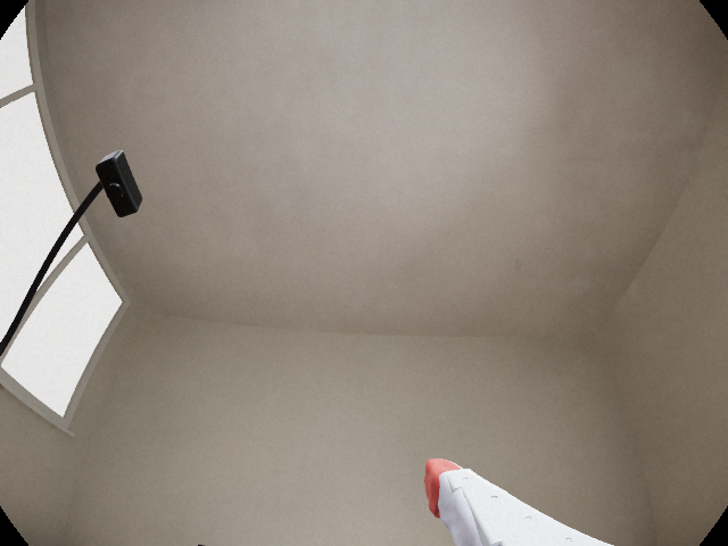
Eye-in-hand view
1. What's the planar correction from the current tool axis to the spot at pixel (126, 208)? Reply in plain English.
About 25.8 cm to the left and 12.9 cm up.
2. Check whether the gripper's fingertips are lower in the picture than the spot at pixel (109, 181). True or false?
True.
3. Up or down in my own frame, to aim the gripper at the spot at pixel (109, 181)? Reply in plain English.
For pointing at the spot at pixel (109, 181), the required vertical shift in the gripper's own frame is up.
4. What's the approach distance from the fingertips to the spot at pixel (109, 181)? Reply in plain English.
That'd be 14.0 cm.
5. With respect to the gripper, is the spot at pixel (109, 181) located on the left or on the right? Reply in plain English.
Left, judging by the image.
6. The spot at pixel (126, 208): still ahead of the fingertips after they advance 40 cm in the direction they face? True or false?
false
